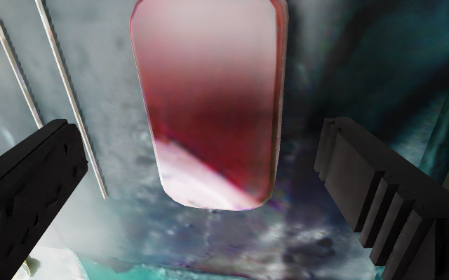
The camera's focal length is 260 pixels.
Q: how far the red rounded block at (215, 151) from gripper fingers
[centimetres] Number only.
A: 2
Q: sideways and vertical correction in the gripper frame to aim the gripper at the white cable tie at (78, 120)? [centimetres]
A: left by 7 / down by 2
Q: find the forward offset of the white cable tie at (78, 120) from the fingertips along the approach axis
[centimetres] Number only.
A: 7
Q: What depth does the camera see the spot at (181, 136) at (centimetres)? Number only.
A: 9
